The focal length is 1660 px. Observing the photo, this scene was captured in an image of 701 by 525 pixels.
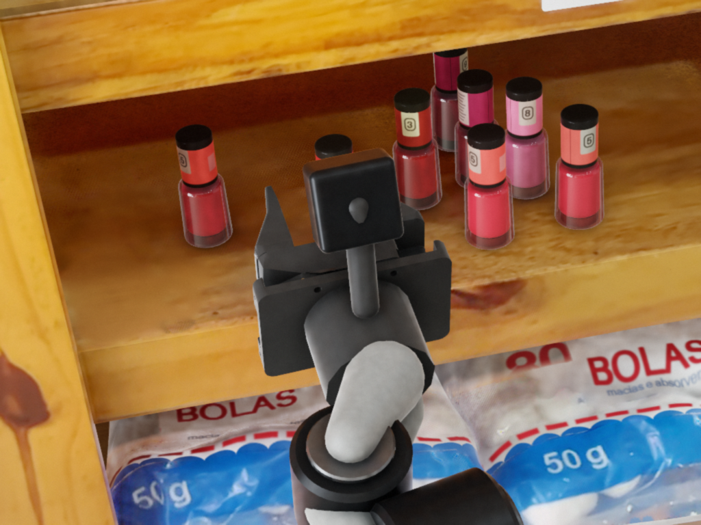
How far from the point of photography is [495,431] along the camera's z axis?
108.2 cm

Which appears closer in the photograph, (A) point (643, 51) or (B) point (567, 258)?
(B) point (567, 258)

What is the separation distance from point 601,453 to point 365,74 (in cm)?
31.7

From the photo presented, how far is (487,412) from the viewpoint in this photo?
109.5 centimetres

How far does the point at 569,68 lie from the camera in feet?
3.817

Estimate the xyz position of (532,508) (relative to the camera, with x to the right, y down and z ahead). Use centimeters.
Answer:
(11.5, 15.6, 105.0)

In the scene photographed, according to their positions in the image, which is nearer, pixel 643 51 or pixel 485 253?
pixel 485 253

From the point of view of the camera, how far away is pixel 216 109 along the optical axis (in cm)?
115.5

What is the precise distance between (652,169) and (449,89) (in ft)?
0.451

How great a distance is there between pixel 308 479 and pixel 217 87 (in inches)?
18.73

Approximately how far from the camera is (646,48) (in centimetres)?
117.9

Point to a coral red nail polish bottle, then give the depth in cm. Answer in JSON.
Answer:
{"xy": [495, 203], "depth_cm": 97.1}

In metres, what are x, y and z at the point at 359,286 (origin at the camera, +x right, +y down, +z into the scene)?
(0.004, 0.012, 0.816)

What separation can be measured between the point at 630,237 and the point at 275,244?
0.246 metres

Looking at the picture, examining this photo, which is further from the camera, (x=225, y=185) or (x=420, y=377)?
(x=225, y=185)

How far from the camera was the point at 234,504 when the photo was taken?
101.7cm

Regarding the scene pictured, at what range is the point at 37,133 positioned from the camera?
45.12 inches

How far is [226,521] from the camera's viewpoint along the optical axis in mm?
1020
